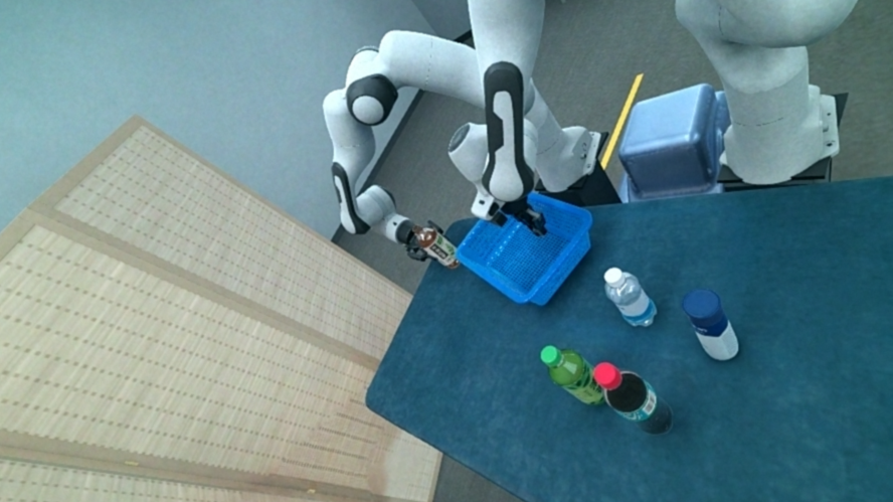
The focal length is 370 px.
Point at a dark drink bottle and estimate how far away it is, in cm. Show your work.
Position in the image: (651, 417)
Endpoints: (625, 418), (653, 390)
Apparent size = √((653 - 625)² + (418 - 390)²) = 40 px
Actual size ≈ 5.8 cm
Depth = focal length × actual size / apparent size = 370 × 5.8 / 40 = 53.6 cm
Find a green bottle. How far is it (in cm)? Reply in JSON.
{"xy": [569, 376], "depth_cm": 62.0}
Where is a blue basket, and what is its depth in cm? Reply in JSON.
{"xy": [577, 240], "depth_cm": 82.4}
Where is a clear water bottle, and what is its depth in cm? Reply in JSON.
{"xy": [643, 311], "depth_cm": 69.8}
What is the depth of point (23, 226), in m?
0.907
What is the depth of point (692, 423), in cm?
61.2
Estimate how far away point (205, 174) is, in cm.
138.8
